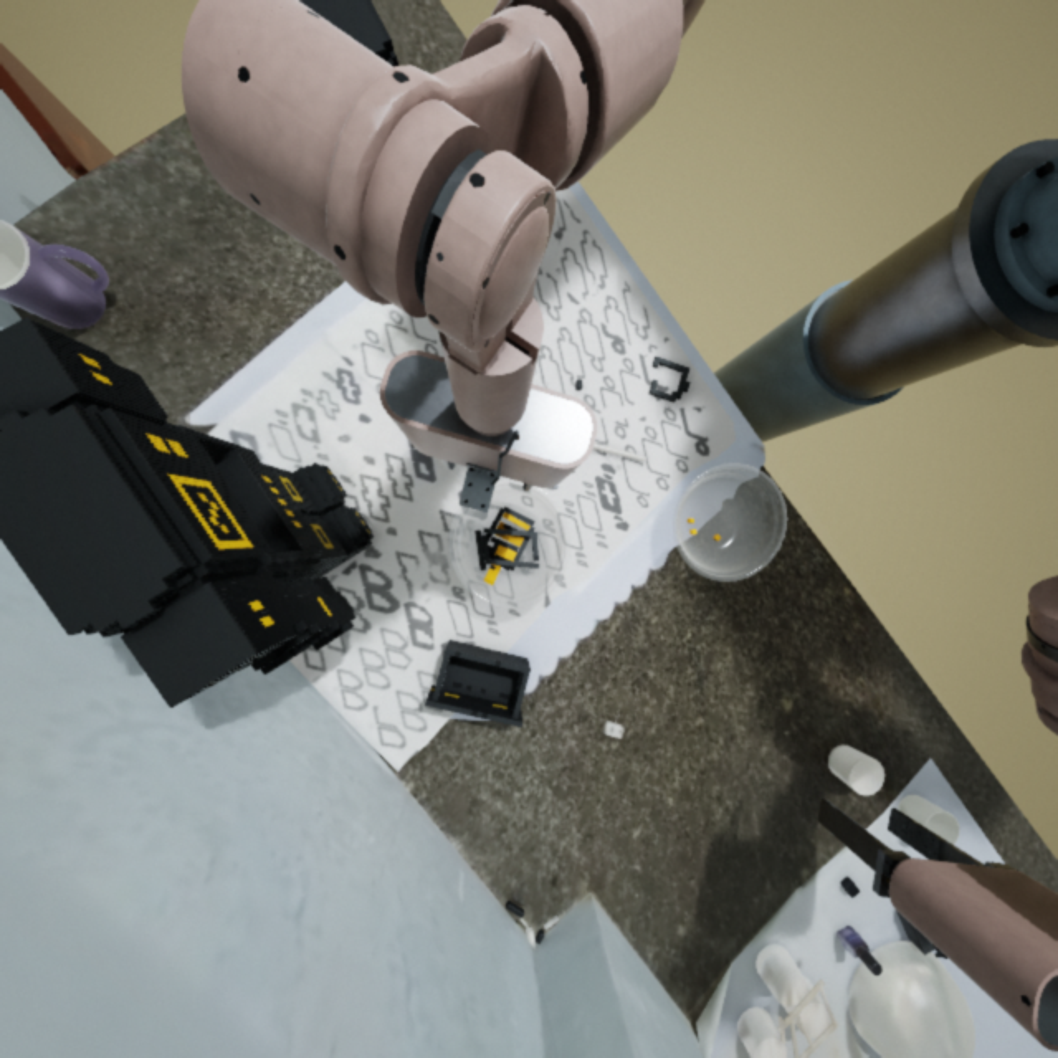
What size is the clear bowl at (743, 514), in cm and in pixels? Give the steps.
Actual span ≈ 15.6 cm
Edges: (687, 564), (771, 480)
Apparent span = √((771 − 687)² + (564 − 480)²) = 119 px
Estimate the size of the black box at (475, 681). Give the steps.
Actual span ≈ 10.7 cm
Edges: (440, 673), (523, 692)
Apparent span = √((523 − 440)² + (692 − 673)²) = 85 px
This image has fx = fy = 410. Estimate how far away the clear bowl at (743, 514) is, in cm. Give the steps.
Depth = focal length × actual span / apparent span = 410 × 15.6 / 119 = 53.7 cm
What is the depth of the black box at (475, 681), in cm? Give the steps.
Depth = focal length × actual span / apparent span = 410 × 10.7 / 85 = 51.6 cm
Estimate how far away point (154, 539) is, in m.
0.23
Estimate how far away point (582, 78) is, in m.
0.16
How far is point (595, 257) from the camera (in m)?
0.57
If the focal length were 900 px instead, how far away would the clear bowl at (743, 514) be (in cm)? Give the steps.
Depth = focal length × actual span / apparent span = 900 × 15.6 / 119 = 118.0 cm
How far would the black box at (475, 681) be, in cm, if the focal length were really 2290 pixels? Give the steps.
Depth = focal length × actual span / apparent span = 2290 × 10.7 / 85 = 288.3 cm
